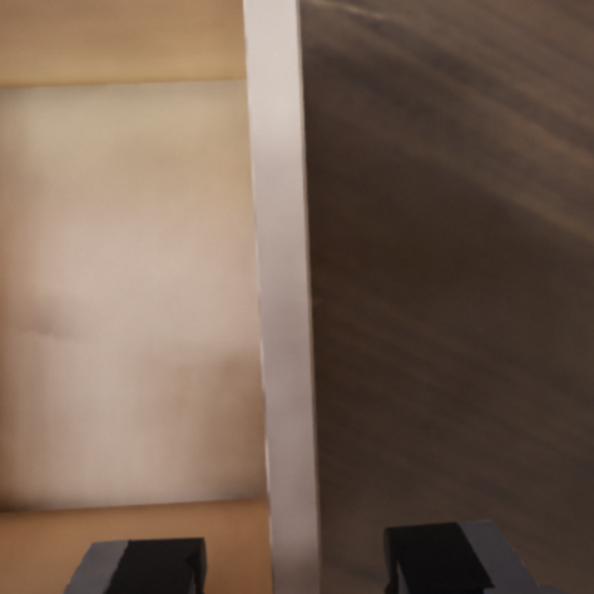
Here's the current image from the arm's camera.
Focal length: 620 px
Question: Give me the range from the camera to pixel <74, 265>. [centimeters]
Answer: The camera sees pixel <74, 265> at a depth of 15.0 centimeters.

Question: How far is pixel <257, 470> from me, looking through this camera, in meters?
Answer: Looking through the camera, pixel <257, 470> is about 0.160 meters away.

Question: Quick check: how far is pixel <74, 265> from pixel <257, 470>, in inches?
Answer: distance from pixel <74, 265> to pixel <257, 470> is roughly 2.7 inches

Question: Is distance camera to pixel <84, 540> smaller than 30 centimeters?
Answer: Yes

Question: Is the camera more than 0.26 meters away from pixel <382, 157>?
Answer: No

